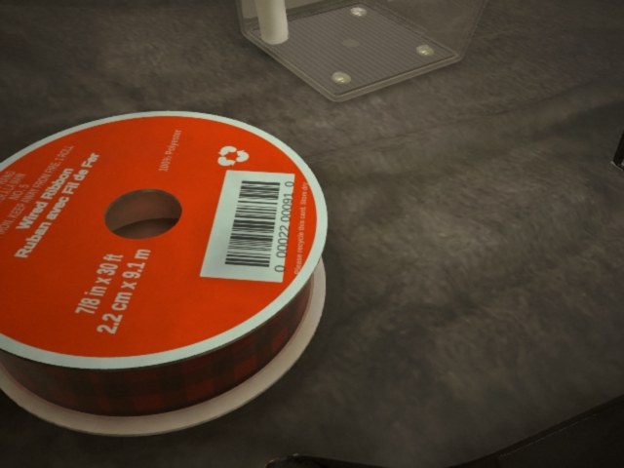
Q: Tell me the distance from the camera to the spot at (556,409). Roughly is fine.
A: ~15 cm
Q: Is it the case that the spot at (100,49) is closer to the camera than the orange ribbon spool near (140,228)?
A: no
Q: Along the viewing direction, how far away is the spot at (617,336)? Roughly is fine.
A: ~17 cm
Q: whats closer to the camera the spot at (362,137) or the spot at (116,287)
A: the spot at (116,287)
